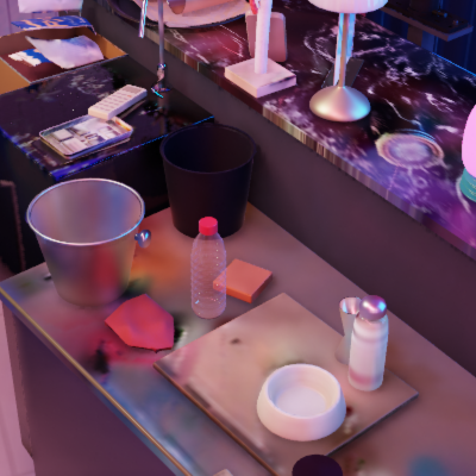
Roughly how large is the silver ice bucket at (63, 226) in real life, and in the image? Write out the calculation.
Actual size: about 22.1 cm
Edge pixels: (70, 179), (121, 294)
Size in pixels = sqrt((121 - 70)^2 + (294 - 179)^2) = 126 px
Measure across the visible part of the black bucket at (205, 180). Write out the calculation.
Actual size: about 15.5 cm
Edge pixels: (165, 180), (249, 180)
Size in pixels = 249 - 165 = 84 px
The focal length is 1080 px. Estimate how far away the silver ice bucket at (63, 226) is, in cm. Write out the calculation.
Distance from the camera = focal length * actual size / size in pixels = 1080 * 22.1 / 126 = 189.4 cm
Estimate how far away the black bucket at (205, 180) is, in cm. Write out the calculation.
Distance from the camera = focal length * actual size / size in pixels = 1080 * 15.5 / 84 = 199.3 cm
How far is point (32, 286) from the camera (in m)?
1.899
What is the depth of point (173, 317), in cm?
184.8
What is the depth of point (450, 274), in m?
1.727
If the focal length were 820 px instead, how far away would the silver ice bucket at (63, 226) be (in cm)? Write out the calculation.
Distance from the camera = focal length * actual size / size in pixels = 820 * 22.1 / 126 = 143.8 cm
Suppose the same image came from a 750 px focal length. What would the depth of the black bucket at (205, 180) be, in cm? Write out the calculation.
Distance from the camera = focal length * actual size / size in pixels = 750 * 15.5 / 84 = 138.4 cm
